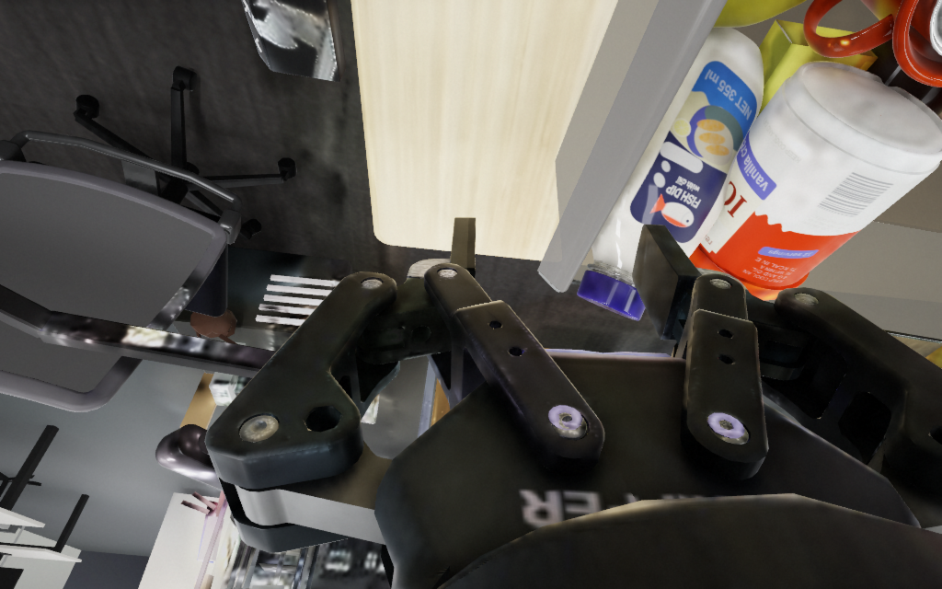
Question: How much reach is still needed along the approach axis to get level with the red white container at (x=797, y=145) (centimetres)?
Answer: 10.0cm.

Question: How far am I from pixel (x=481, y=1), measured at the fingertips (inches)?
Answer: 7.9in.

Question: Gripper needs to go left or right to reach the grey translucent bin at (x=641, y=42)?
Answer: Right.

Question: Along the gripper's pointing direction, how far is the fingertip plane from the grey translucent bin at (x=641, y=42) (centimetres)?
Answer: 6.7cm.

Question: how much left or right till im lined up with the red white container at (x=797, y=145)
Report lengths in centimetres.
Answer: Right by 13.5cm.

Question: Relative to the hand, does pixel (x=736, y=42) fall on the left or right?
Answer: Right.

